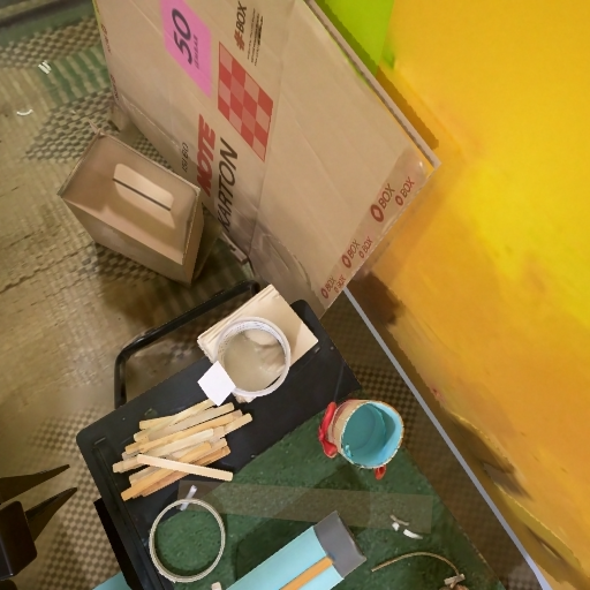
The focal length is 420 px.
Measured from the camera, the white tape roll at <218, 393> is 49.0 cm away.
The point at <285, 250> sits 67.9 cm from the camera.
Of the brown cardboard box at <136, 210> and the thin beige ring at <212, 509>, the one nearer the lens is the thin beige ring.
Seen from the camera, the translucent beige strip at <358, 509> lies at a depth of 54.5 cm.
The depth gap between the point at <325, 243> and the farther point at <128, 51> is 19.0 cm.
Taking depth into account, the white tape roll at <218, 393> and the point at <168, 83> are 51.2 cm apart.
